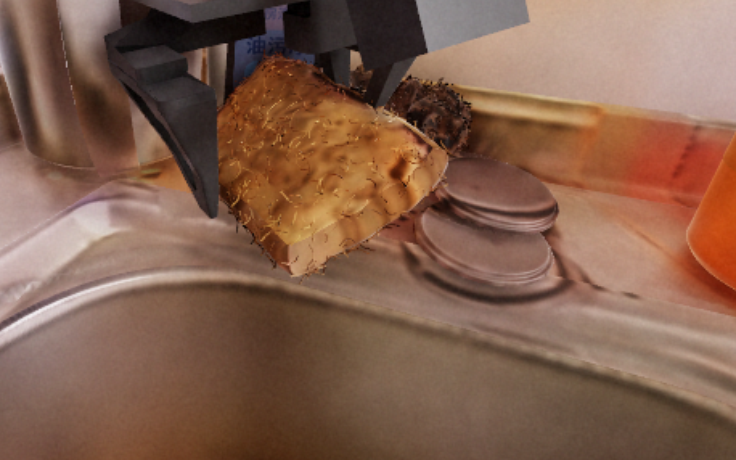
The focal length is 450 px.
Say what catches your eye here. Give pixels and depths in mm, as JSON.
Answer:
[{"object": "sink stopper", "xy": [478, 264], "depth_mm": 222}, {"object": "brown sponge", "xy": [328, 151], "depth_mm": 210}]

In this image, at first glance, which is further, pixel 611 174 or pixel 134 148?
pixel 611 174

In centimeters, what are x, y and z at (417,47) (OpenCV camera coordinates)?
(1.1, -4.5, 11.0)

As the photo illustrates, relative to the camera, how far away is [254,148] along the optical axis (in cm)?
21.7

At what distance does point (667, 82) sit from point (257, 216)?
10.80 inches

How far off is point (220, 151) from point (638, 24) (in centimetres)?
26.5

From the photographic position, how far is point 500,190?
26.1 cm

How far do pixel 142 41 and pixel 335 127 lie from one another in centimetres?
9.7

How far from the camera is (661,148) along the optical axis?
1.068 feet

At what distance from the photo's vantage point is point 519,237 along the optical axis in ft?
0.804

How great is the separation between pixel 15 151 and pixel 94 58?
156 millimetres

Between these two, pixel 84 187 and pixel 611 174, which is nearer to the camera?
pixel 84 187

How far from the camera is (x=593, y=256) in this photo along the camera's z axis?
0.860 ft

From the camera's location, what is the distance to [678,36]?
0.981 ft

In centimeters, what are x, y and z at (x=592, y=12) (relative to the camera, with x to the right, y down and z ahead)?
(13.5, -13.8, 29.7)

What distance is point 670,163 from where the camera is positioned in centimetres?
33.0

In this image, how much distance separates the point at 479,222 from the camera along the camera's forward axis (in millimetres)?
242
